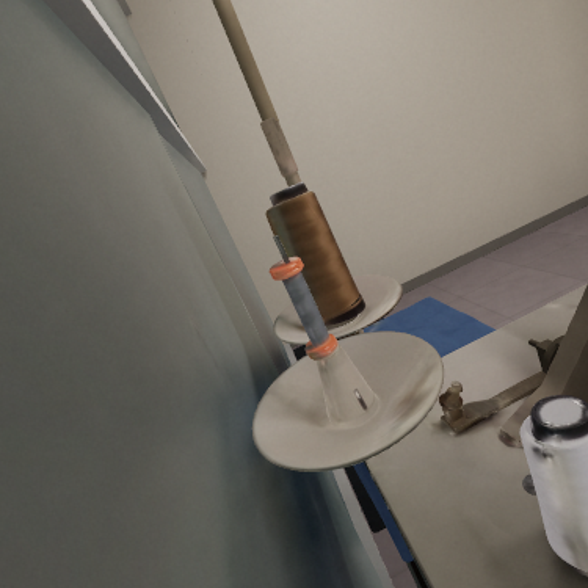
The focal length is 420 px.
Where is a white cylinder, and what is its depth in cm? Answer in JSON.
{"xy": [568, 475], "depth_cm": 25.6}
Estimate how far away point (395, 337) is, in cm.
29.4
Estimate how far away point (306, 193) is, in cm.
34.7
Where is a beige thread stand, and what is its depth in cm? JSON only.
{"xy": [348, 392], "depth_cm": 24.7}
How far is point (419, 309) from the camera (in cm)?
86.7
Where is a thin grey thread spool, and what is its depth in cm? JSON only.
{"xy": [301, 294], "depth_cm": 23.3}
